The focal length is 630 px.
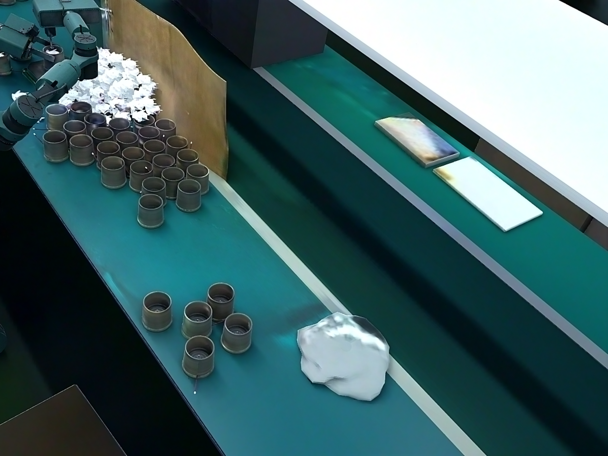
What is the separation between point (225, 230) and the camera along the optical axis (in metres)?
1.570

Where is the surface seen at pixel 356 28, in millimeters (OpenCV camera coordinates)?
(87, -332, 1051)

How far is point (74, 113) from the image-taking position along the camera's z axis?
5.661ft

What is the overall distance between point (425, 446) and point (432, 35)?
766 millimetres

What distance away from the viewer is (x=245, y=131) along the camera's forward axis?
1.901 m

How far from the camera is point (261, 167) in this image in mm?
1783

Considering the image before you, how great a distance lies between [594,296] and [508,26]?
31.53 inches

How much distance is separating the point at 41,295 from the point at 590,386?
179.2 centimetres

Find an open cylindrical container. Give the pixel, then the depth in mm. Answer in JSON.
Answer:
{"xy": [194, 313], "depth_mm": 1334}

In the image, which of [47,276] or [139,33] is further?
[47,276]

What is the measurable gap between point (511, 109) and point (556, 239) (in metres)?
0.943

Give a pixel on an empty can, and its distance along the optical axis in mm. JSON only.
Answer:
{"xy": [78, 147], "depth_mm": 1614}

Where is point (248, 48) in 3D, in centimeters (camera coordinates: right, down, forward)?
(-18.7, -60.9, 213.7)

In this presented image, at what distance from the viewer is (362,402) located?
4.171 ft

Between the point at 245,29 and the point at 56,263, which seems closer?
the point at 245,29

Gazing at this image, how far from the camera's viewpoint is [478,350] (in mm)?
1425

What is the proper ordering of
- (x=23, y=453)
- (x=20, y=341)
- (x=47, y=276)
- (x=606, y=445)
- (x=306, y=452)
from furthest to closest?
(x=47, y=276) → (x=20, y=341) → (x=23, y=453) → (x=606, y=445) → (x=306, y=452)

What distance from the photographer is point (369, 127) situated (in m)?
2.031

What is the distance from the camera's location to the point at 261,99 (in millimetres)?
2050
